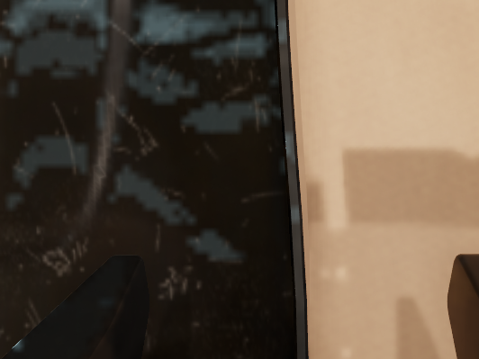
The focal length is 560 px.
Q: How should I move — left/right, up/down — so the gripper aims at the spot at pixel (149, 328)?
(A) left 3.1 cm, up 3.6 cm
(B) right 3.1 cm, up 3.6 cm
(C) right 3.1 cm, down 3.6 cm
(D) left 3.1 cm, down 3.6 cm
A: D
Q: Say the depth of the spot at pixel (149, 328).
(A) 11.9 cm
(B) 7.4 cm
(C) 30.6 cm
(D) 19.1 cm
A: A
